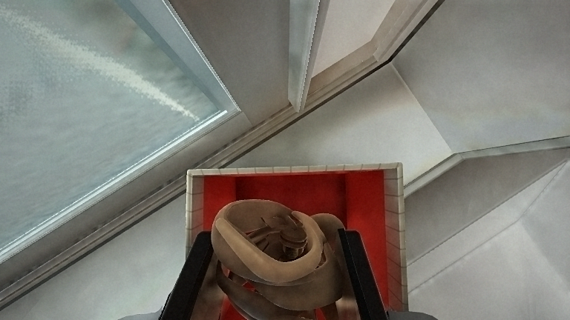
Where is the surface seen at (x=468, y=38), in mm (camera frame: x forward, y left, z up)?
(123, -78, 52)

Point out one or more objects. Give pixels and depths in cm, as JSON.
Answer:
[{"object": "tan hair clip", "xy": [270, 252], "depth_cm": 9.9}]

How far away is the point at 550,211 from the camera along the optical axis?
0.369 metres

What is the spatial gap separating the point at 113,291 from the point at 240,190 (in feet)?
0.325

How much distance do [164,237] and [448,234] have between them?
27.7 cm

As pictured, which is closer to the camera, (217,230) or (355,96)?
(217,230)

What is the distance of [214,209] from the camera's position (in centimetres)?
12.5

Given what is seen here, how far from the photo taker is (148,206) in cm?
16.9

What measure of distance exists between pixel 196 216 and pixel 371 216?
0.073 metres

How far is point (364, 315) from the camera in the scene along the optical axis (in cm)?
6.0

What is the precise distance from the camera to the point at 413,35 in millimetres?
154

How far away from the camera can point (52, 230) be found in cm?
13.1

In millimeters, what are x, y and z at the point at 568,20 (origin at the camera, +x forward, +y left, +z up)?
(88, -85, 42)

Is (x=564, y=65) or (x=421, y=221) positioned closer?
(x=564, y=65)

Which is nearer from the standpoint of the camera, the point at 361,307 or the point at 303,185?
the point at 361,307

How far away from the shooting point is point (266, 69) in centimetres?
10.5

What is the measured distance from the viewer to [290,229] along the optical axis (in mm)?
93

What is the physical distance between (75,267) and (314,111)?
0.177 meters
